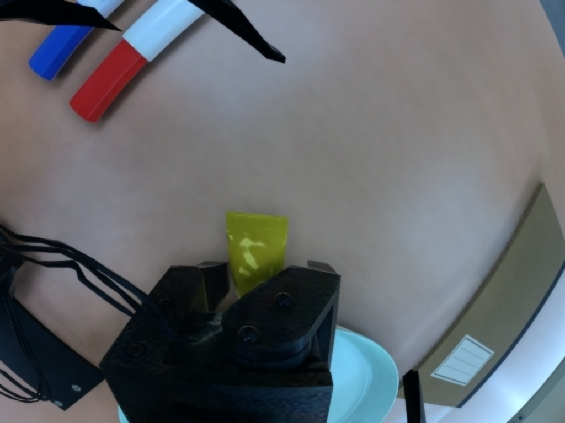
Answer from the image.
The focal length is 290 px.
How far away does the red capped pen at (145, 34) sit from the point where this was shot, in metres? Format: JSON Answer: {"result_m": 0.086}
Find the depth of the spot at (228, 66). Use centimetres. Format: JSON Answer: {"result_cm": 11.2}
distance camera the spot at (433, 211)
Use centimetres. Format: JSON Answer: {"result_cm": 15.2}
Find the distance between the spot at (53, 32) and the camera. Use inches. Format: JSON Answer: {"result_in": 3.0}
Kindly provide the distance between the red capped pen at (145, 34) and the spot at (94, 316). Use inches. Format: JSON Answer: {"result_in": 5.5}
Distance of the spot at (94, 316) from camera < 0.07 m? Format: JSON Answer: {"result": false}
